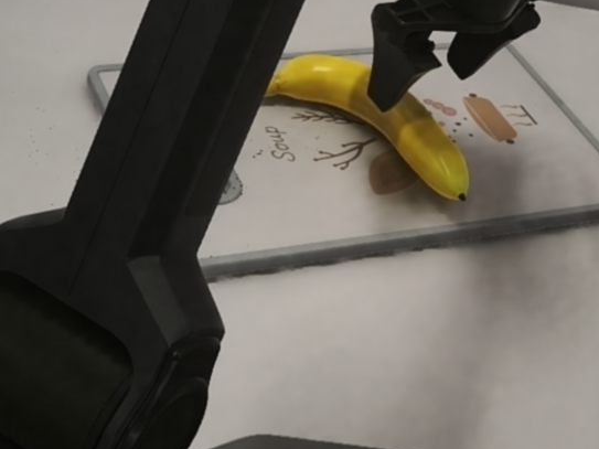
How far away from the viewer does the point at (63, 140) sit? Report lengths in cm.
=> 83.8
Measure the straight-line distance from the point at (402, 102) to the point at (398, 207). Report lengths in cm.
=> 8.4
What's the camera depth reading for the yellow banana at (437, 160)? Report lengths in cm.
=> 81.8
i need the depth for the point at (268, 113)
Report lengths in cm.
=> 88.5
Camera-to-point at (398, 207) range? Report lengths in cm.
=> 82.5
In three-dimensional space, how far apart are the point at (556, 429) and the yellow banana at (437, 160)? Report lengths in cm.
=> 20.6
Estimate how far from the lens the point at (198, 307) is. Report lengths in cm.
=> 45.0
How much is the distance from the point at (63, 140) to the point at (198, 307)? Report lengths in cm.
=> 41.6
